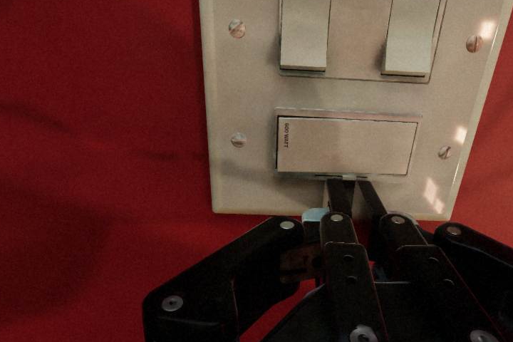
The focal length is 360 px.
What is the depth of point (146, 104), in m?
0.158
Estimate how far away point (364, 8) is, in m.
0.136
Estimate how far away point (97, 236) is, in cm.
19.0
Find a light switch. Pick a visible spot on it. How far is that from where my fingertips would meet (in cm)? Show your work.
Where the fingertips would meet: at (345, 197), depth ≈ 17.3 cm
Light switch: at (406, 25), depth ≈ 13.9 cm
Forward = object depth - fingertip depth = 13.9 - 17.3 = -3.4 cm
Right of the fingertips ≈ 1.9 cm
Down from the fingertips ≈ -6.7 cm
Straight-line distance = √(forward² + right² + down²) = √((-3.4)² + 1.9² + (-6.7)²) = 7.7 cm
